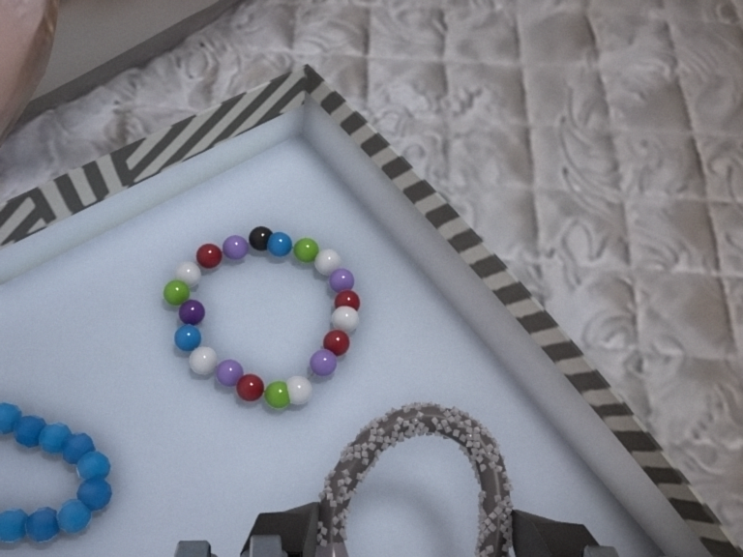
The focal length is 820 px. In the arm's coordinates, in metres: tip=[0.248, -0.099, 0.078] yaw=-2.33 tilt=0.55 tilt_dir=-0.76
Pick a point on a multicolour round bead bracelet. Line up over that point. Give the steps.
Multicolour round bead bracelet: pixel (278, 243)
Going straight down, the gripper lands at: (407, 543)
Error right in the picture ~ -0.050 m
Error up in the picture ~ 0.105 m
Picture right, in the arm's axes = (cos(yaw), sin(yaw)) = (cos(-2.33), sin(-2.33)) = (-0.688, -0.725)
Picture up, in the arm's axes = (-sin(yaw), cos(yaw)) = (0.725, -0.688)
Move = error right * picture right + error up * picture up = -0.050 * (-0.688, -0.725) + 0.105 * (0.725, -0.688) = (0.111, -0.036) m
New position = tip + move = (0.248, -0.099) + (0.111, -0.036) = (0.359, -0.135) m
Length of the move = sqrt(0.111**2 + (-0.036)**2) = 0.117 m
Lined up before moving (within 0.02 m)? 0.117 >= 0.02, so no
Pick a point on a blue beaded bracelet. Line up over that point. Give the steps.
Blue beaded bracelet: pixel (58, 437)
Going straight down, the gripper lands at: (407, 543)
Error right in the picture ~ -0.114 m
Error up in the picture ~ 0.027 m
Picture right, in the arm's axes = (cos(yaw), sin(yaw)) = (cos(-2.33), sin(-2.33)) = (-0.688, -0.725)
Picture up, in the arm's axes = (-sin(yaw), cos(yaw)) = (0.725, -0.688)
Move = error right * picture right + error up * picture up = -0.114 * (-0.688, -0.725) + 0.027 * (0.725, -0.688) = (0.098, 0.064) m
New position = tip + move = (0.248, -0.099) + (0.098, 0.064) = (0.346, -0.035) m
Length of the move = sqrt(0.098**2 + 0.064**2) = 0.117 m
Lined up before moving (within 0.02 m)? 0.117 >= 0.02, so no
